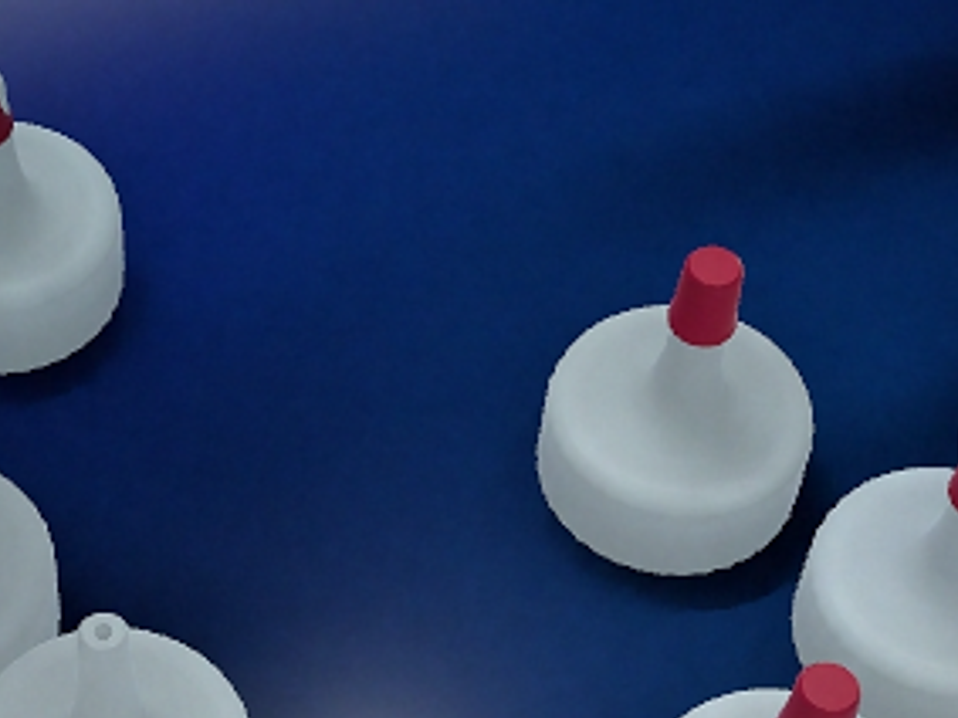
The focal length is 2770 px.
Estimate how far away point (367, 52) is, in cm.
39.3
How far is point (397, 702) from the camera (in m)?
0.333
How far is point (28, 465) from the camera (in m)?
0.352
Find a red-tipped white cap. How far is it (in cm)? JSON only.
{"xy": [682, 469], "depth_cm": 33.4}
